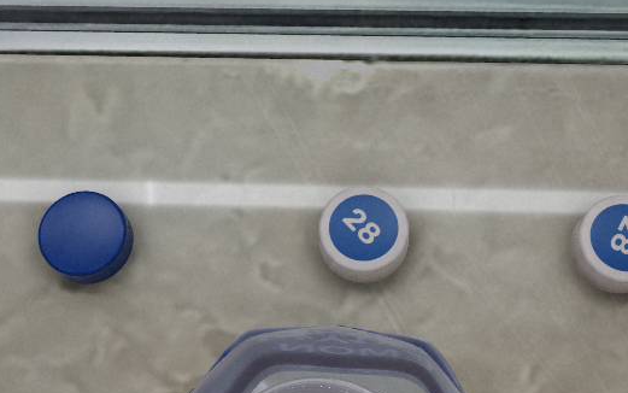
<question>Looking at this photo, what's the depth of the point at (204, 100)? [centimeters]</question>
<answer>36.9 centimetres.</answer>
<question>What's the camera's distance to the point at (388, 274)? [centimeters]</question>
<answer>34.4 centimetres.</answer>
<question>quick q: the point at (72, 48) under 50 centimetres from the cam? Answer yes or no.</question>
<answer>Yes.</answer>
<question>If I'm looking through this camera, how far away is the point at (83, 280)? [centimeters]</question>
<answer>34.5 centimetres.</answer>
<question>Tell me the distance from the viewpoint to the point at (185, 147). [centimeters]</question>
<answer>36.4 centimetres.</answer>
